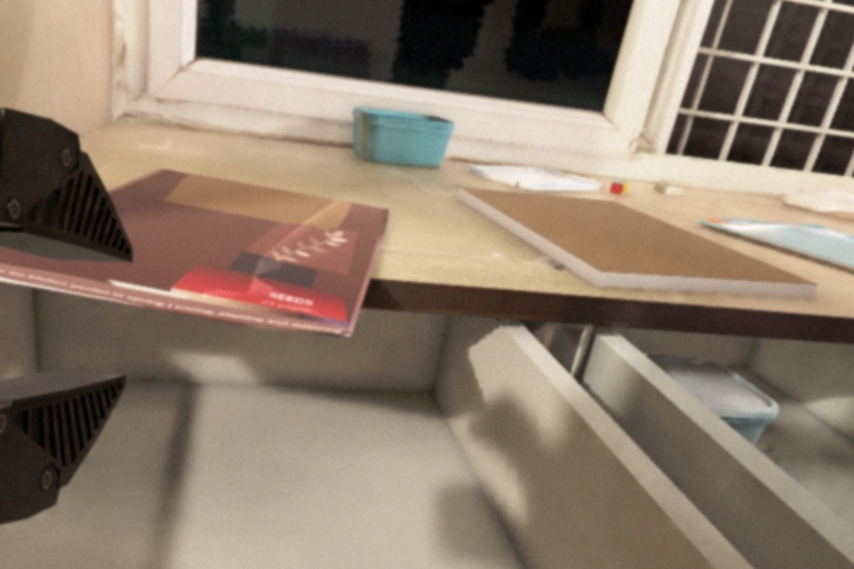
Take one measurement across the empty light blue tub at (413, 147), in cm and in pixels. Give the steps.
Real size: about 13.2 cm
Edges: (353, 133), (447, 144)
Size in the image = sqrt((447 - 353)^2 + (144 - 133)^2) = 95 px
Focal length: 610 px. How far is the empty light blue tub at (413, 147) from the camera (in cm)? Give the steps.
Depth = focal length * real size / size in the image = 610 * 13.2 / 95 = 84.8 cm
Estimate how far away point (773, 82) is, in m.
1.273
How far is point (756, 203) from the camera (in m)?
0.983
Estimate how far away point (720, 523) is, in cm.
31.9
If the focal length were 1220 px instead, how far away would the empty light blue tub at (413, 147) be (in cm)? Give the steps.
Depth = focal length * real size / size in the image = 1220 * 13.2 / 95 = 169.5 cm
